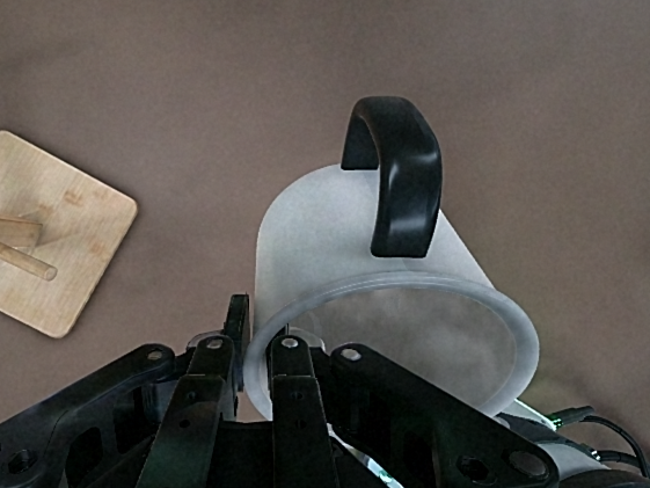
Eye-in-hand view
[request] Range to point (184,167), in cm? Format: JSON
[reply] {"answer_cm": 38.6}
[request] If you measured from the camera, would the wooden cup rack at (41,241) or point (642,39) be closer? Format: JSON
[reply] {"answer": "wooden cup rack at (41,241)"}
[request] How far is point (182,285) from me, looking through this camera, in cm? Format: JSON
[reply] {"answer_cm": 38.5}
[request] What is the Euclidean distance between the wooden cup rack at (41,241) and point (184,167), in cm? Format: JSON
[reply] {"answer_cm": 16.4}
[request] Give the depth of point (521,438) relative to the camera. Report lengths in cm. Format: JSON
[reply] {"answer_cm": 9.3}
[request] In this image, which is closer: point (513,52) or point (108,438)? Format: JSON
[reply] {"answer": "point (108,438)"}
